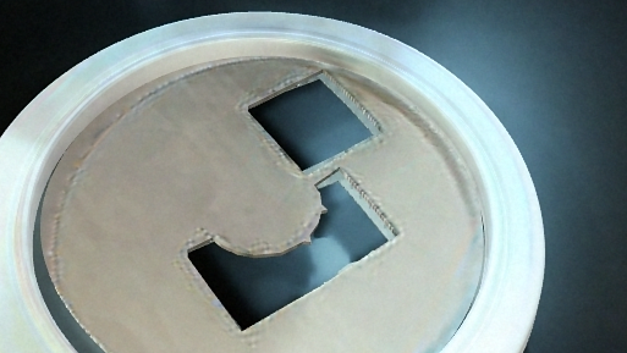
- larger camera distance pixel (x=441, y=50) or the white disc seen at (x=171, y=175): Pixel (x=441, y=50)
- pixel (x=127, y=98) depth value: 0.325 m
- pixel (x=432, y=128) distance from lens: 0.322 m
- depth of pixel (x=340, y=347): 0.270 m
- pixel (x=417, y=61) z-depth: 0.333 m
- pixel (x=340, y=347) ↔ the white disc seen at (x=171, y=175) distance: 0.083 m
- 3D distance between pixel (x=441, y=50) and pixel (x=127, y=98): 0.128 m
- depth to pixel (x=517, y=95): 0.358 m
